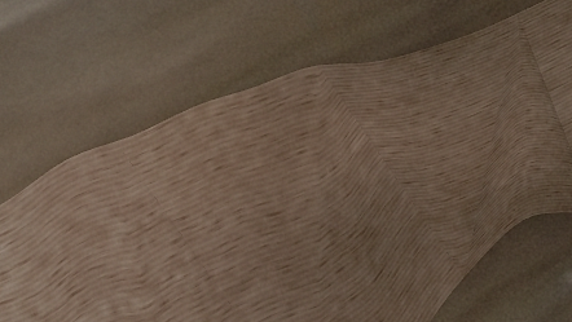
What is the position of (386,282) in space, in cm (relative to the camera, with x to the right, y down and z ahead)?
(2.2, 2.7, 20.7)

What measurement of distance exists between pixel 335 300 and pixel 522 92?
6.3 centimetres

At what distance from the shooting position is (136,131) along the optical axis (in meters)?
0.211

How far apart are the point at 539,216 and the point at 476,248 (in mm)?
17

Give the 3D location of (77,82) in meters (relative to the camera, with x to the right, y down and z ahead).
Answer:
(-0.046, -0.017, 0.213)

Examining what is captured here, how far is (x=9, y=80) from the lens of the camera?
21.2 cm

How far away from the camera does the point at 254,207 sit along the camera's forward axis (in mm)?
208

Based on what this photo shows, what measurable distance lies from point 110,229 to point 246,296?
0.032m

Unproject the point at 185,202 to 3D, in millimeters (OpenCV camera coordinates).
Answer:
(-22, 9, 207)

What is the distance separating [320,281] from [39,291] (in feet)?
0.195

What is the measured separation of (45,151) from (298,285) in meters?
0.062

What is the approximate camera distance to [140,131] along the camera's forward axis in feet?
0.694

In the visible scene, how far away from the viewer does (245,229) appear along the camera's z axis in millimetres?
207

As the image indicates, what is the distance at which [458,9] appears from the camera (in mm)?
220

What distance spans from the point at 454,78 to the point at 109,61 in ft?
0.253

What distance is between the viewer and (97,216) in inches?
8.12

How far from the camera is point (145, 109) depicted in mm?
212

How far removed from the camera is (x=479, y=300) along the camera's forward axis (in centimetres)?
20.9
